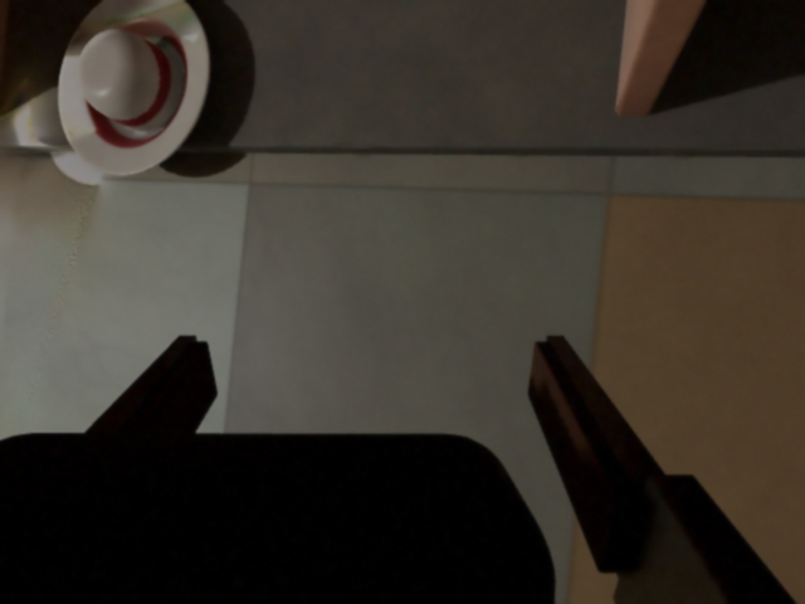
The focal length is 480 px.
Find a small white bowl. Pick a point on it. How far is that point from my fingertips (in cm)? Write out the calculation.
Where the fingertips would meet: pixel (371, 367), depth ≈ 11.1 cm
Small white bowl: pixel (126, 84), depth ≈ 39.3 cm
Ahead = object depth - fingertip depth = 39.3 - 11.1 = 28.2 cm
Right of the fingertips ≈ -22.1 cm
Down from the fingertips ≈ -19.5 cm
Distance = √(ahead² + right² + down²) = √(28.2² + (-22.1)² + (-19.5)²) = 40.8 cm
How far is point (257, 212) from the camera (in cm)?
43.5
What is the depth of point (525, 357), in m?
0.36
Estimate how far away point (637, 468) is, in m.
0.07
